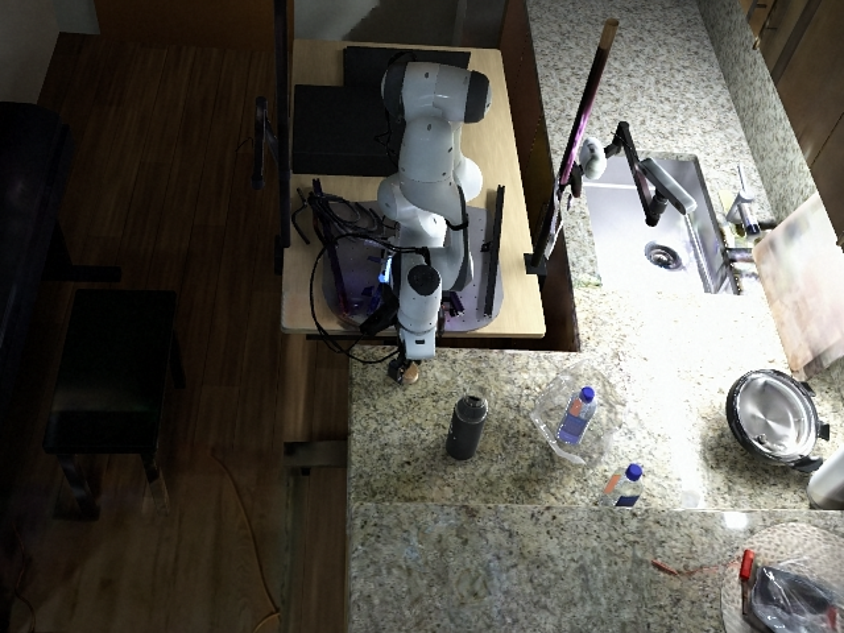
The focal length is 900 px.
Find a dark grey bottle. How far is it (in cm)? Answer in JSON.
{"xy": [464, 421], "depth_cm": 190.1}
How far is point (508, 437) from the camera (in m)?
2.08
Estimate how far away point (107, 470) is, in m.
2.92
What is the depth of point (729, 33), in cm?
299.5
